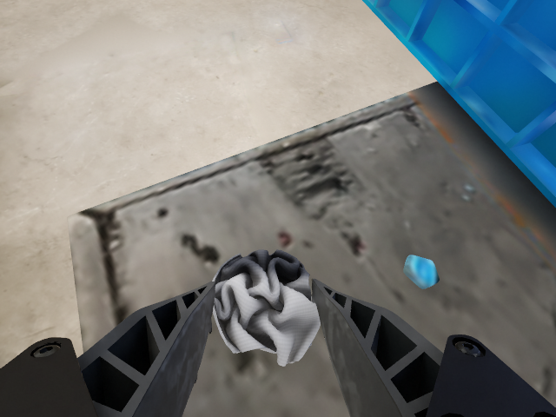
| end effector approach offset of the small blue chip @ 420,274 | 0.015 metres |
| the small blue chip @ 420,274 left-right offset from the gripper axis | 0.080 metres to the right |
